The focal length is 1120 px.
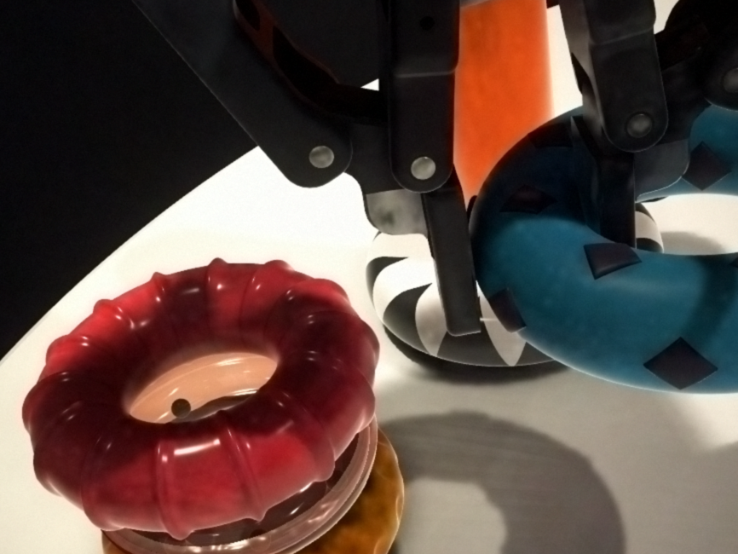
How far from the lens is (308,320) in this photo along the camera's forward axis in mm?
292

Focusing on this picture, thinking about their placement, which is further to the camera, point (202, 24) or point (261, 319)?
point (261, 319)

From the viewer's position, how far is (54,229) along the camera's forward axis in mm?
1989

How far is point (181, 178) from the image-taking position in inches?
72.69

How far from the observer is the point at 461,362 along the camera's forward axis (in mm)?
368

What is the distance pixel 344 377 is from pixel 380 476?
0.047m

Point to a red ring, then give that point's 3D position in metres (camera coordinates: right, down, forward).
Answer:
(84, 361), at (-0.076, 0.023, 0.296)

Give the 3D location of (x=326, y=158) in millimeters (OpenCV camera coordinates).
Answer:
(-8, -22, 207)

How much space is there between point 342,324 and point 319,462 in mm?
40

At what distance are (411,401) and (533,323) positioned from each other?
6.22 inches

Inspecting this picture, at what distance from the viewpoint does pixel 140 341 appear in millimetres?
309

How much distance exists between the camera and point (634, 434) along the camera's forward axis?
0.340 meters

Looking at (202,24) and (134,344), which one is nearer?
(202,24)

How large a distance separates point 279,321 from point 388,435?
7.4cm

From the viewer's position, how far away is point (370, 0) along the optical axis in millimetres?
1569

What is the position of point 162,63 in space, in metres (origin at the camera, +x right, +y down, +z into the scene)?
(-0.318, -0.328, 1.719)

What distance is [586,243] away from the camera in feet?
0.701
